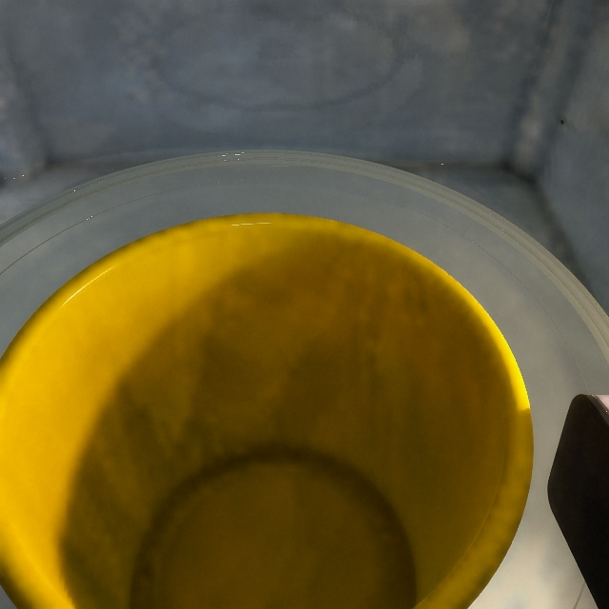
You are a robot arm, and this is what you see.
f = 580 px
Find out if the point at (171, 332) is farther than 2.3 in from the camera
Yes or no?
Yes
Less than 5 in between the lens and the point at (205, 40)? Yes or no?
No
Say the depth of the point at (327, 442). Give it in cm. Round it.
I'd say 17 cm.
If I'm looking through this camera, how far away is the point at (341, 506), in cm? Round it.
The camera is 17 cm from the point at (341, 506).
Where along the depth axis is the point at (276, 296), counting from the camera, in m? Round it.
The camera is 0.13 m from the point at (276, 296).
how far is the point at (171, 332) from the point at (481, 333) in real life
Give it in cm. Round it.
It's about 7 cm.
